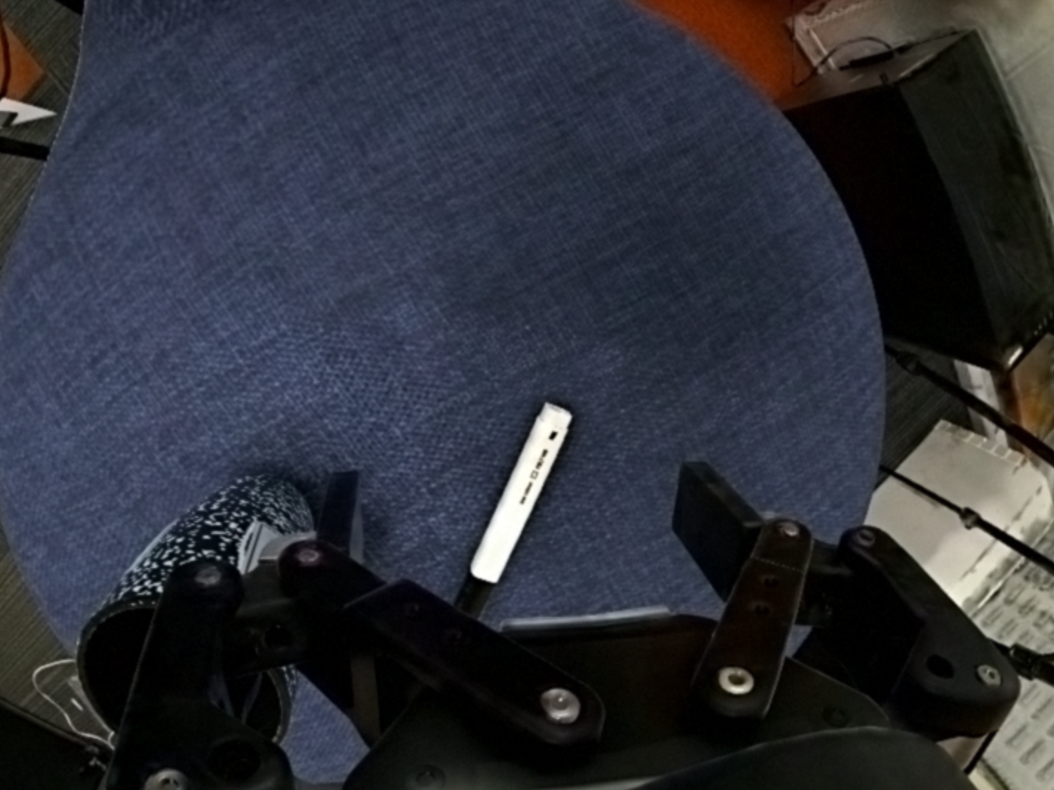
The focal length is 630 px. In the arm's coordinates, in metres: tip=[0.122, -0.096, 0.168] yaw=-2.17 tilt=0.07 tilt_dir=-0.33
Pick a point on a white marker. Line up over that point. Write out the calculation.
White marker: pixel (520, 508)
Spot straight below the gripper: (467, 363)
Offset right in the image ≈ 0.029 m
Offset up in the image ≈ -0.077 m
Image right, in the arm's axes = (cos(yaw), sin(yaw)) = (cos(-2.17), sin(-2.17)) = (-0.564, -0.826)
Image up, in the arm's axes = (-sin(yaw), cos(yaw)) = (0.826, -0.564)
Move = offset right × image right + offset up × image up = 0.029 × (-0.564, -0.826) + (-0.077) × (0.826, -0.564) = (-0.080, 0.019) m
Goal = tip + move = (0.122, -0.096) + (-0.080, 0.019) = (0.042, -0.077) m
Length of the move = √((-0.080)² + 0.019²) = 0.082 m
Lined up to begin with (within 0.02 m)? 0.082 ≥ 0.02, so no
